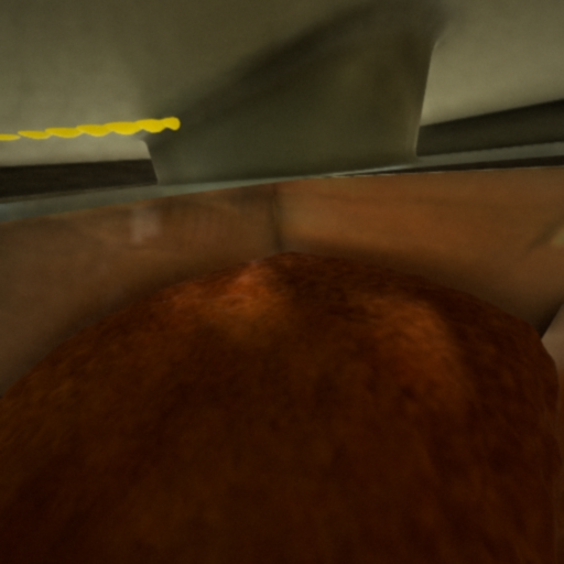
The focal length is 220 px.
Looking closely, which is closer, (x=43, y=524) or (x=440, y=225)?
(x=43, y=524)

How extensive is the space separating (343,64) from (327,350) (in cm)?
3.2

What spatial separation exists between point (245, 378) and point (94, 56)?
0.04 meters

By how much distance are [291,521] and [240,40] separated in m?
0.04

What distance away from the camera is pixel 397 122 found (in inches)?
0.72

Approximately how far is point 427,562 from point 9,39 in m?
0.05

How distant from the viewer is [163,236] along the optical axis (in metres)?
0.08

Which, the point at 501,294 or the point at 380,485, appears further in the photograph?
the point at 501,294

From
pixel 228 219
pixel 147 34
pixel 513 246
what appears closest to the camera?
pixel 147 34

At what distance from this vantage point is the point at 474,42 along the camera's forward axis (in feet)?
0.07

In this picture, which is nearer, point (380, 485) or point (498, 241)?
point (380, 485)

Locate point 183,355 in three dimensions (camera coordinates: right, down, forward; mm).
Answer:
(-18, 13, 40)

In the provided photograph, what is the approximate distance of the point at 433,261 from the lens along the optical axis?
7.1cm

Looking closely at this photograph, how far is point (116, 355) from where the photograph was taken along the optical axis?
4.4cm

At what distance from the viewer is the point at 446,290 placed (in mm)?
47

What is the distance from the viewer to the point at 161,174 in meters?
0.05

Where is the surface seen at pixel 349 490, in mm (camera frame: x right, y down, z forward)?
(6, 20, 21)

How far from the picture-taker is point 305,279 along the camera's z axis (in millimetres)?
62

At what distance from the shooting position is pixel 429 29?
0.65 inches

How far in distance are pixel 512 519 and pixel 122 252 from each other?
0.10 meters

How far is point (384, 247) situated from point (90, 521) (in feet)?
0.30

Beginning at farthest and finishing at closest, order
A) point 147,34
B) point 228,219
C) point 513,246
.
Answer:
1. point 228,219
2. point 513,246
3. point 147,34

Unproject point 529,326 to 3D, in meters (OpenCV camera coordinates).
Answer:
(0.047, 0.008, 0.041)
